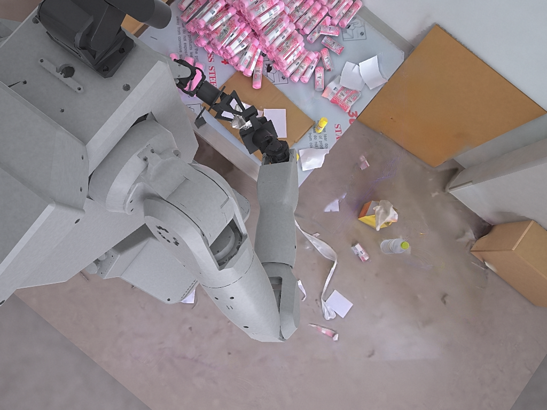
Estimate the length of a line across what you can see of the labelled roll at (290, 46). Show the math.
Actual span ≈ 12.3 cm
Edge pixels: (277, 60), (301, 35)
Span in pixels = √((301 − 277)² + (60 − 35)²) = 35 px
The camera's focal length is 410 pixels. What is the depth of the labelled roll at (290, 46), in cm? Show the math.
Distance from the camera = focal length × actual span / span in pixels = 410 × 12.3 / 35 = 144.1 cm
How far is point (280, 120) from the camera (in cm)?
146.0
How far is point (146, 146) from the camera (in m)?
0.576
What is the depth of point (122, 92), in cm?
52.6
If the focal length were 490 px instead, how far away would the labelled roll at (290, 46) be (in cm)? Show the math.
Distance from the camera = focal length × actual span / span in pixels = 490 × 12.3 / 35 = 172.2 cm
